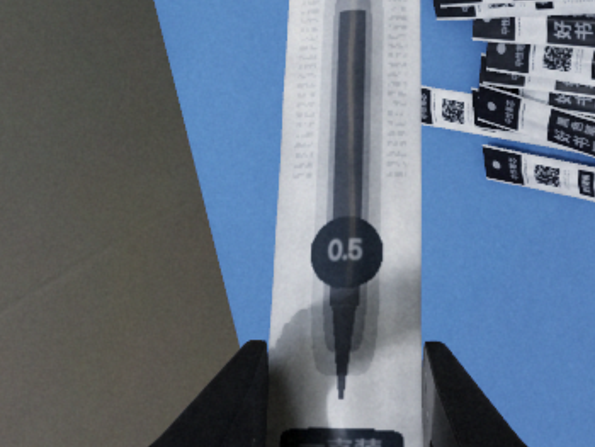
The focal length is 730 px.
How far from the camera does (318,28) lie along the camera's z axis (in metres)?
0.13

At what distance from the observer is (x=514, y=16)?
0.35 m

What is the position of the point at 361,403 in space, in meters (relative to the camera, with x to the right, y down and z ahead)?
(0.010, 0.028, 0.115)

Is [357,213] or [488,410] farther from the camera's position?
[357,213]

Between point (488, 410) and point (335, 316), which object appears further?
point (335, 316)

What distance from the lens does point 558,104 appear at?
0.36 m

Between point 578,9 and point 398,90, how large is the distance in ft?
0.79

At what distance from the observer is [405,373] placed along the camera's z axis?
11.6cm

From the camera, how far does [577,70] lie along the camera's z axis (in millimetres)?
342

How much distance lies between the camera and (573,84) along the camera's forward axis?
13.77 inches

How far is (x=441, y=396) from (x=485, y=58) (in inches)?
12.56

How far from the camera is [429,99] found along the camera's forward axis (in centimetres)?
42.2

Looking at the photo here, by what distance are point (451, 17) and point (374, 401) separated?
29.5cm

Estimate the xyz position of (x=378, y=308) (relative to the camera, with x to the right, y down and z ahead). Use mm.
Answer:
(13, 14, 119)

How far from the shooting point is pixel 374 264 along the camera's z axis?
12.1cm

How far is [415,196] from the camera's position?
0.12 meters

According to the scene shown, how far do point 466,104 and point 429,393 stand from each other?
324mm

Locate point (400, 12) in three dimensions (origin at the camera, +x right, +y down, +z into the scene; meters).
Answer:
(0.019, -0.039, 0.130)

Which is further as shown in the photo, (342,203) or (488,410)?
(342,203)
